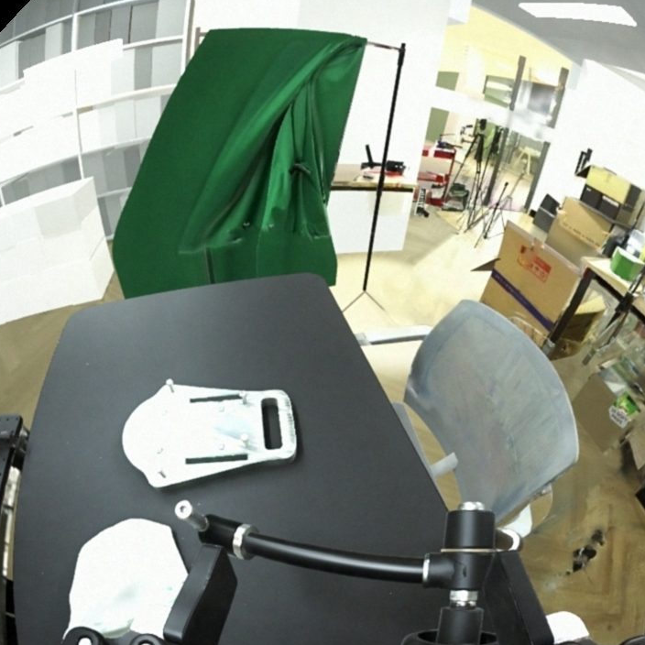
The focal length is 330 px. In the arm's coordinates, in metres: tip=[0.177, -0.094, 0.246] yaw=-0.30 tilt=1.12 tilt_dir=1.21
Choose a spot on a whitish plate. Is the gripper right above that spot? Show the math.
Whitish plate: at (230, 426)
Going straight down, the gripper lands at: (327, 601)
Gap right in the image ~ -0.163 m
Gap up in the image ~ 0.233 m
Image right, in the arm's axes = (cos(yaw), sin(yaw)) = (cos(-0.30), sin(-0.30)) = (0.955, -0.296)
Image up, in the arm's axes = (-sin(yaw), cos(yaw)) = (0.296, 0.955)
Move = gap right * image right + gap up * image up = -0.163 * (0.955, -0.296) + 0.233 * (0.296, 0.955) = (-0.087, 0.271) m
Goal = tip + move = (0.177, -0.094) + (-0.087, 0.271) = (0.090, 0.177) m
Distance to move = sqrt((-0.087)**2 + 0.271**2) = 0.285 m
Lined up (within 0.02 m)? 0.285 >= 0.02, so no
